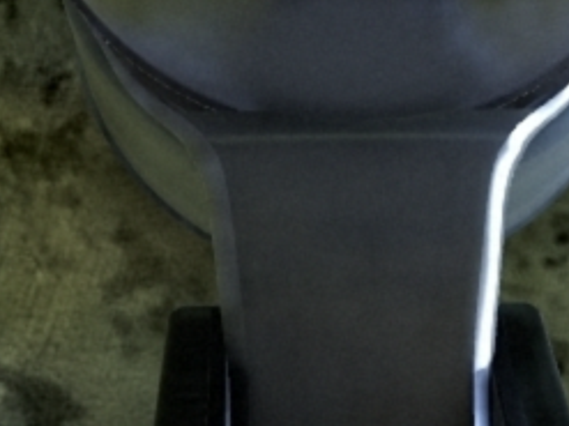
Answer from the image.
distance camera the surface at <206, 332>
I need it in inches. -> 4.9
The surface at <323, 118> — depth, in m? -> 0.124
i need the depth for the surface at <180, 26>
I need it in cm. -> 11.3
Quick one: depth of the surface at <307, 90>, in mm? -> 118
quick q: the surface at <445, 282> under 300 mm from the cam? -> yes
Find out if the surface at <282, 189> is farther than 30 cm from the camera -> no
